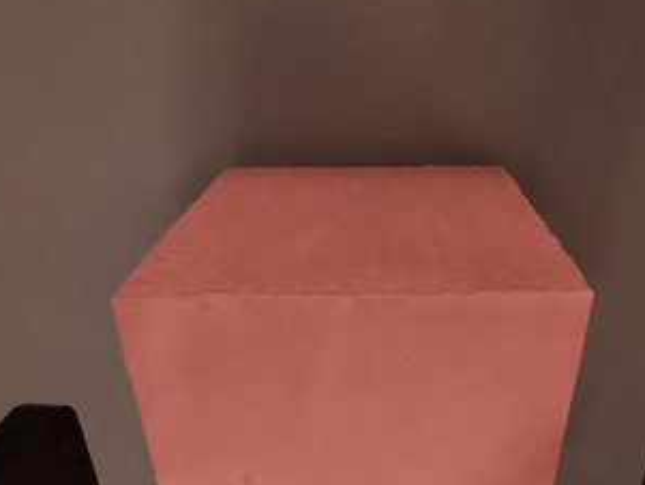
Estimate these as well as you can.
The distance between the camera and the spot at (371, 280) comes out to 7.3 cm.
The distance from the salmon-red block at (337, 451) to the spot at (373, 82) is 7.3 cm.
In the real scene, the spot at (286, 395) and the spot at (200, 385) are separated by 1.1 cm, point to point.
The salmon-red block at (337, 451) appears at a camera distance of 7.9 cm.
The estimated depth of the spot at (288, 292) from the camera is 7.1 cm.
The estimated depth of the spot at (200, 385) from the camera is 7.6 cm.
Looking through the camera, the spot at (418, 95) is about 11.8 cm away.
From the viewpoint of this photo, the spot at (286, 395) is 7.6 cm away.
